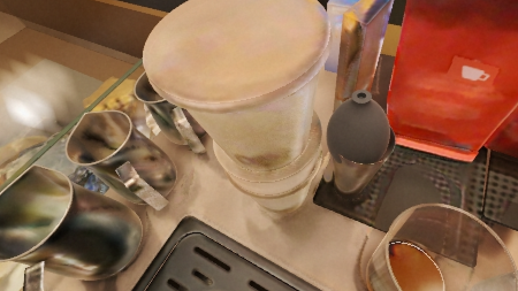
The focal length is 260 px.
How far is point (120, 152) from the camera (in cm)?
23.0
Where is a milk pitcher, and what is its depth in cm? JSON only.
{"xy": [109, 152], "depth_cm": 28.6}
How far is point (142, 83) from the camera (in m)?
0.299
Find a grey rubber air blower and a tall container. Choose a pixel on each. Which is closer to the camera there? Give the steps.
Grey rubber air blower: at (365, 120), depth ≈ 17.9 cm
Tall container: at (237, 70), depth ≈ 10.8 cm
Depths: 10.8 < 17.9
Answer: tall container
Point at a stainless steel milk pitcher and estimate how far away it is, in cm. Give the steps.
Pixel: (28, 231)
Edge pixels: (4, 188), (104, 278)
Span in the image = √((104 - 4)² + (278 - 188)²) = 135 px
Actual span ≈ 11.3 cm
Distance = focal length × actual span / span in the image = 260 × 11.3 / 135 = 21.8 cm
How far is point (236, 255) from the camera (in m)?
0.261
